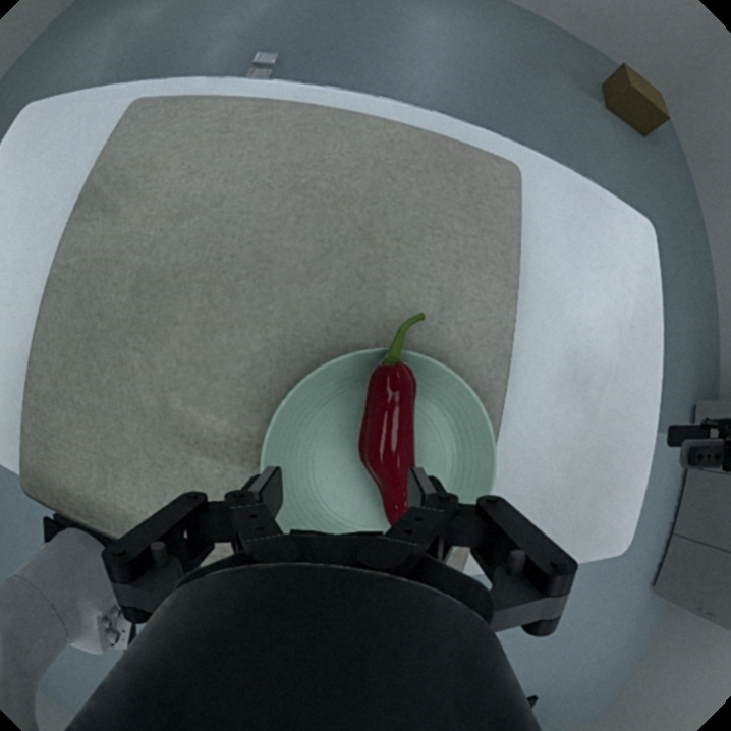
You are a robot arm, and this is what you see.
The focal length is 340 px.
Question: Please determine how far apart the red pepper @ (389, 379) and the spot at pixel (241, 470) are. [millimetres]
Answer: around 150 mm

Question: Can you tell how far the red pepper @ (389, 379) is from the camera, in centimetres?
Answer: around 24.1 cm

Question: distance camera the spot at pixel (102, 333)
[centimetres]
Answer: around 25.7 cm

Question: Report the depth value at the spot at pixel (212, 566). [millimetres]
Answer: around 77 mm

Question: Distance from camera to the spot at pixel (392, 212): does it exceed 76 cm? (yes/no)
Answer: no

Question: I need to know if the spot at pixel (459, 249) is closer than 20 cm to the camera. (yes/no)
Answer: no

